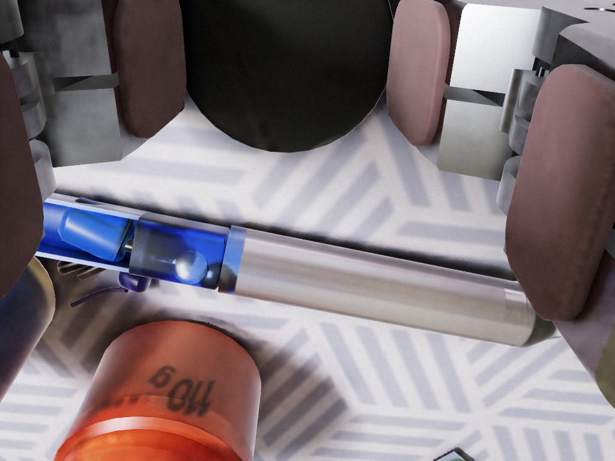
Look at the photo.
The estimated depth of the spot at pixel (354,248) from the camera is 18.7 centimetres.
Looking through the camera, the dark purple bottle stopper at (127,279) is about 18.6 centimetres away.
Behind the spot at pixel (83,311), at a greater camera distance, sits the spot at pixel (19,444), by 3.7 centimetres.
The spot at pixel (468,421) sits 23.2 centimetres from the camera.
